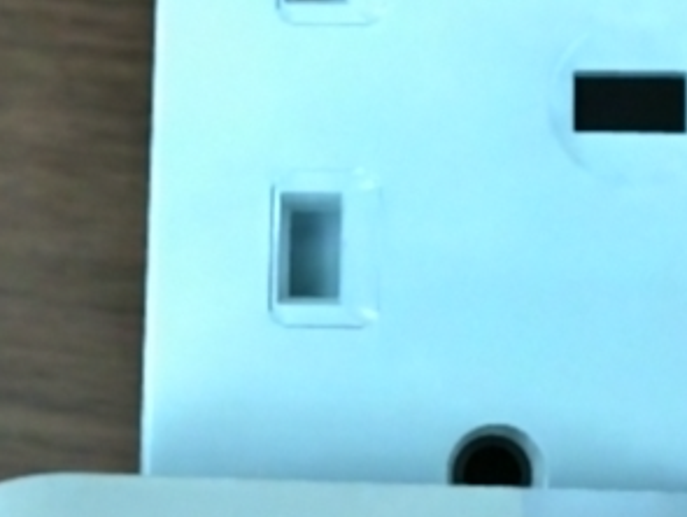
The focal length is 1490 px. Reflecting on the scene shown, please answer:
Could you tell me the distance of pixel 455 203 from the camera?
10.8 centimetres

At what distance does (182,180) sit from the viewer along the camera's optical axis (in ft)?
0.36

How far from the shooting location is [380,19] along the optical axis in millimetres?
111

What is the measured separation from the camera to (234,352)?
0.11 m

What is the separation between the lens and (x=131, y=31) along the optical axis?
0.14 m

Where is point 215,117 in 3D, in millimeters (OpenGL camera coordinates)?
(-9, 10, -111)

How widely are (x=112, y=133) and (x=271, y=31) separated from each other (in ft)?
0.10

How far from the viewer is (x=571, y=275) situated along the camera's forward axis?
107mm

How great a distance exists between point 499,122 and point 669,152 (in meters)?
0.01

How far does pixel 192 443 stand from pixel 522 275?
0.087 feet

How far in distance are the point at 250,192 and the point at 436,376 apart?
19 mm

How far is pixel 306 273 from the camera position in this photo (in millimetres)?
113

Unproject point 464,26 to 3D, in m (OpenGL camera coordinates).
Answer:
(0.009, 0.017, -0.110)

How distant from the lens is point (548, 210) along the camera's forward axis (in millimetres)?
108

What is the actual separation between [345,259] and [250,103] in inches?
0.53

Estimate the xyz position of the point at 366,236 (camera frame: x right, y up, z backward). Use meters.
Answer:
(0.002, 0.002, -0.109)

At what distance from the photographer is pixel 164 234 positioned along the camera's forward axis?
0.11 meters
